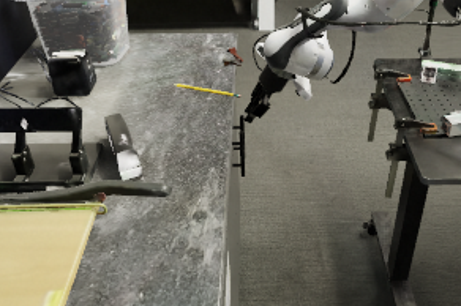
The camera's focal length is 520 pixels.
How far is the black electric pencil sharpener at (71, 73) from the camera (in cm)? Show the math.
Actual span ≈ 11.7 cm
Edge pixels: (71, 49), (71, 96)
Span in pixels = 96 − 49 = 47 px
Depth = focal length × actual span ÷ span in pixels = 520 × 11.7 ÷ 47 = 129.4 cm
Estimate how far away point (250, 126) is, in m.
2.721
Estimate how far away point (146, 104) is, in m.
1.281
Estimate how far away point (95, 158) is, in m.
1.080
